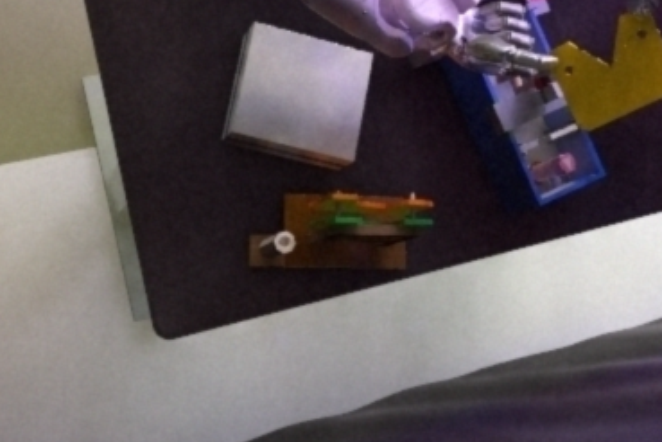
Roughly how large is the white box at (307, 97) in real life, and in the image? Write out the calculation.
True span ≈ 19.4 cm
Edge pixels: (233, 80), (362, 111)
Span in pixels = sqrt((362 - 233)^2 + (111 - 80)^2) = 133 px
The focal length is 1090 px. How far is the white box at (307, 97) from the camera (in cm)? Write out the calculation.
Depth = focal length * true span / span in pixels = 1090 * 19.4 / 133 = 159.0 cm
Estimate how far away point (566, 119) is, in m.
1.697
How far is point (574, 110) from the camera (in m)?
1.468
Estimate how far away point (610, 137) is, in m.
1.818
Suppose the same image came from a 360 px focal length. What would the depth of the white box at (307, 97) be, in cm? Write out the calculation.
Depth = focal length * true span / span in pixels = 360 * 19.4 / 133 = 52.5 cm
